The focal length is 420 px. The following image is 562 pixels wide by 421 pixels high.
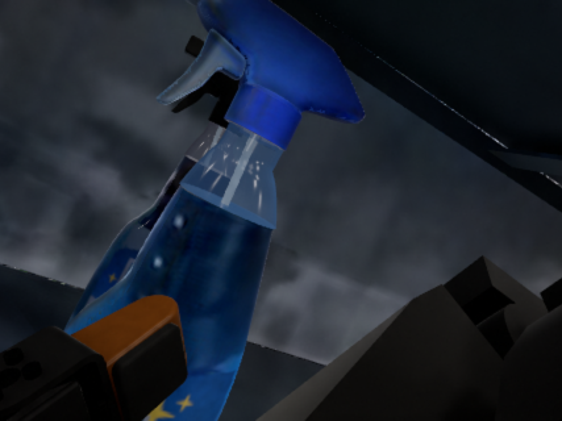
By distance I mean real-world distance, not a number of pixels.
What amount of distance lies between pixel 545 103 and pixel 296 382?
40.1 cm

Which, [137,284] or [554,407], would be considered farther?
[137,284]

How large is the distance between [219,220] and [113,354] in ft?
0.257

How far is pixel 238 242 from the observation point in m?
0.184

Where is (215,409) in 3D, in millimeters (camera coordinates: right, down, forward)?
(-31, 94, 199)

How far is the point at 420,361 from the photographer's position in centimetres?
2.4

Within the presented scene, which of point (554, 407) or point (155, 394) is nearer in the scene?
point (554, 407)

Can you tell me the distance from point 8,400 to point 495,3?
336 mm

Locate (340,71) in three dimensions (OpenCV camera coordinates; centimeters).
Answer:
(2.6, -6.1, 18.5)

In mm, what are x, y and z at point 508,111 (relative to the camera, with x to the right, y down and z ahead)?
(250, -109, 453)

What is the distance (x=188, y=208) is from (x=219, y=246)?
21mm

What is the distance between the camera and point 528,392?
0.054 feet

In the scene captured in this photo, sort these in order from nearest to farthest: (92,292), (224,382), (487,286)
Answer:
(487,286), (224,382), (92,292)

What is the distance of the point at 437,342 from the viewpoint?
2.7 cm

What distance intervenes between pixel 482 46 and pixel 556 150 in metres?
0.227

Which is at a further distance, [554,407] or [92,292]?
[92,292]

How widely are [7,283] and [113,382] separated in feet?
1.227

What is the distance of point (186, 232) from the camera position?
0.586 ft

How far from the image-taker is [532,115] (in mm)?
430

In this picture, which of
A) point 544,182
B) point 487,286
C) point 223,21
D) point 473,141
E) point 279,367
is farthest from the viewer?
point 544,182

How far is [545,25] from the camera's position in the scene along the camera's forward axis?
0.915ft

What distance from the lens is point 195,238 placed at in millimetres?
179

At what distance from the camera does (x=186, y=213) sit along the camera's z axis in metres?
0.179
